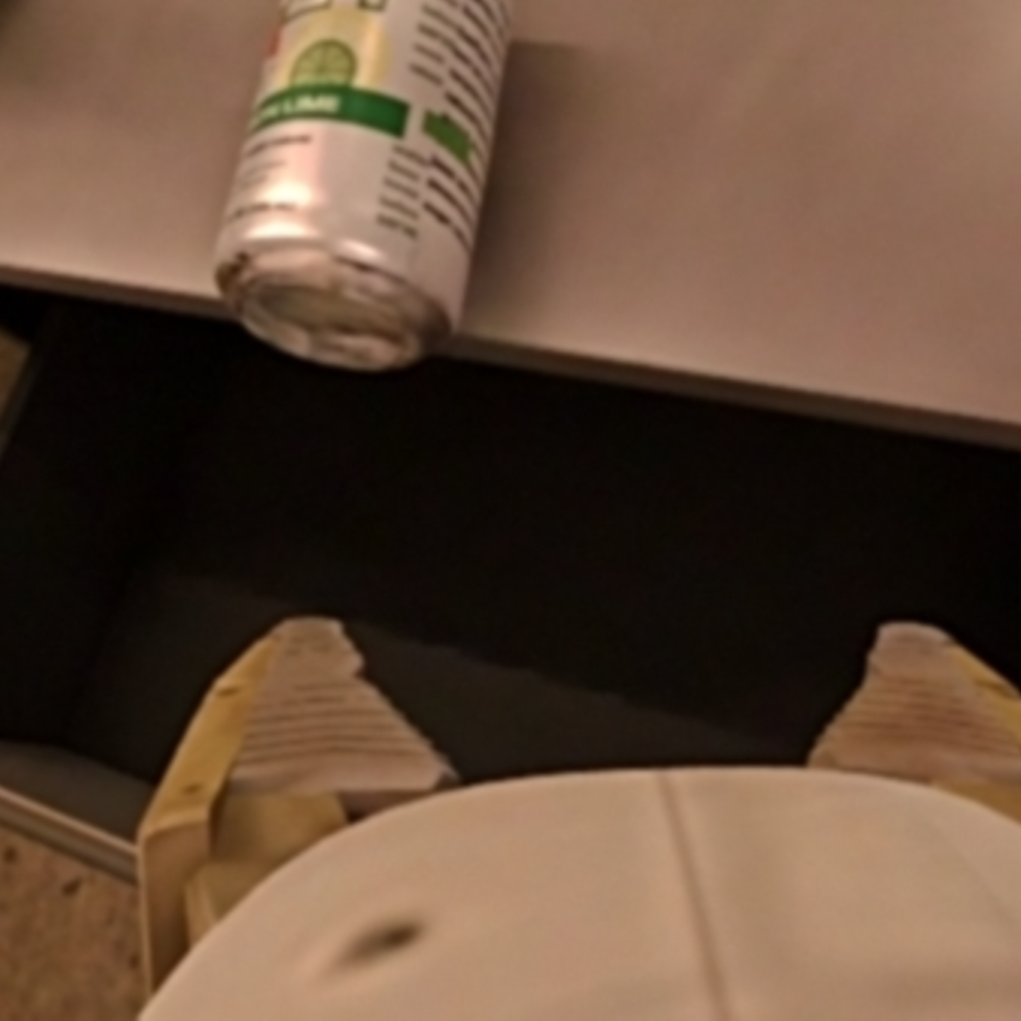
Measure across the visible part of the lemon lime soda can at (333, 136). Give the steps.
Actual span ~ 6.2 cm
Edge pixels: (250, 121), (487, 165)
Apparent span = sqrt((487 - 250)**2 + (165 - 121)**2) = 241 px
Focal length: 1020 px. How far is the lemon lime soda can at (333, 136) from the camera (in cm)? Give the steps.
Depth = focal length * actual span / apparent span = 1020 * 6.2 / 241 = 26.2 cm
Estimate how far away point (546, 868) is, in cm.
6.6
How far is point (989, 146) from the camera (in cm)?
26.1
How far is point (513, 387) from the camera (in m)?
0.562
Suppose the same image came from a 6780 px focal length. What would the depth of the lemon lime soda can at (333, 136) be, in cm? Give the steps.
Depth = focal length * actual span / apparent span = 6780 * 6.2 / 241 = 174.4 cm
